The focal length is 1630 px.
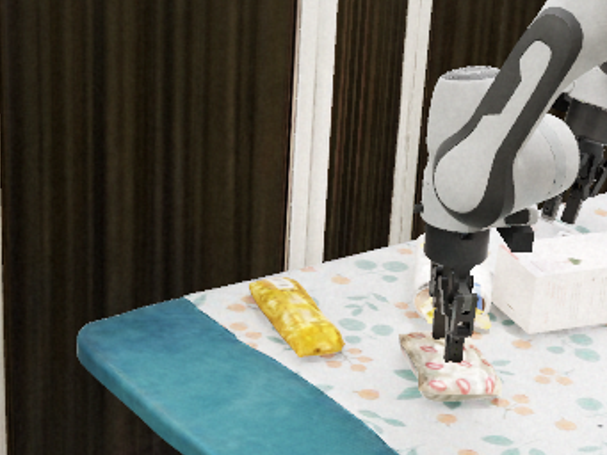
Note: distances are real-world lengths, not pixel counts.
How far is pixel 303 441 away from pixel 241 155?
31.42 inches

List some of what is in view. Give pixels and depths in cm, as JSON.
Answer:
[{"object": "golden yellow package", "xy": [319, 338], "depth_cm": 194.9}, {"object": "pale gold package", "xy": [429, 358], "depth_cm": 189.4}]

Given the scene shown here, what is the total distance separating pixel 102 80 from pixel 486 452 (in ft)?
2.943

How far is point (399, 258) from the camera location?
2225mm

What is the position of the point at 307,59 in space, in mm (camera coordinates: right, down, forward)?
(6, -253, 2458)

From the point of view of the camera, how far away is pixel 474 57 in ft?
9.746

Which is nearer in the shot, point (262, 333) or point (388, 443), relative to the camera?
point (388, 443)

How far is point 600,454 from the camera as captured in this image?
177.3 cm

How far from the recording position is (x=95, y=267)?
2.481 m

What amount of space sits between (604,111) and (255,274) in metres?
0.655

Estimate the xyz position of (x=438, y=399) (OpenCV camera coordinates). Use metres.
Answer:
(0.154, 0.196, 1.851)

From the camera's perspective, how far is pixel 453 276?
1.838m

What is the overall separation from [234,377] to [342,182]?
33.76 inches

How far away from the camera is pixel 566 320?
6.675ft

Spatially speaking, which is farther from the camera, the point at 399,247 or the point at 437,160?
the point at 399,247

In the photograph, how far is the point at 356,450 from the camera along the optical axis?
1.762 metres

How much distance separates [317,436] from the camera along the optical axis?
1.787 metres

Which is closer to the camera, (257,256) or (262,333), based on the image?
(262,333)
